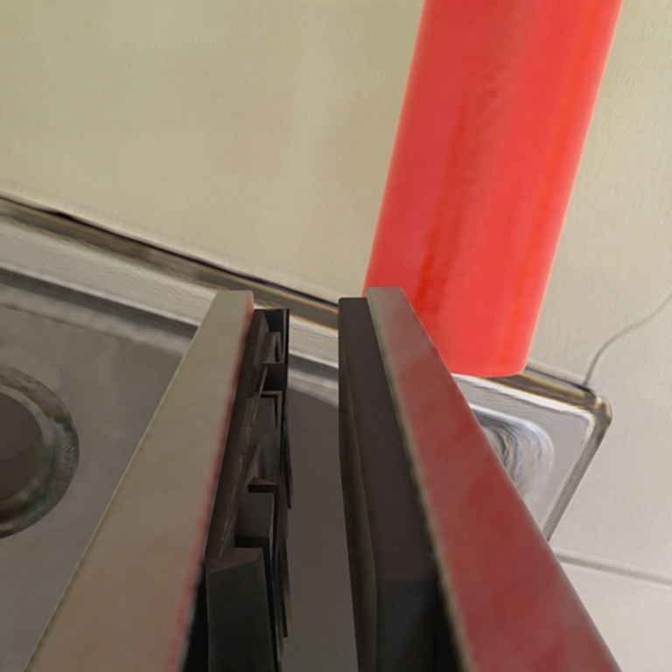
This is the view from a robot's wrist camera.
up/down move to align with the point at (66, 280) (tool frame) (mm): down 28
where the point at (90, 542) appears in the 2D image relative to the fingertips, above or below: below
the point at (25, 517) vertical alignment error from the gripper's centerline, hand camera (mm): down 221
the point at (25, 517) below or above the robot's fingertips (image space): below
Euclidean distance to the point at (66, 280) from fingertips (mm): 153
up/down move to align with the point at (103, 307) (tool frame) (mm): down 40
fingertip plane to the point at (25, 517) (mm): 314
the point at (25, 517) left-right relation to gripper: left
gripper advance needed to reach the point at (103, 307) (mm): 144
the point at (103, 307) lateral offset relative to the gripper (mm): left 60
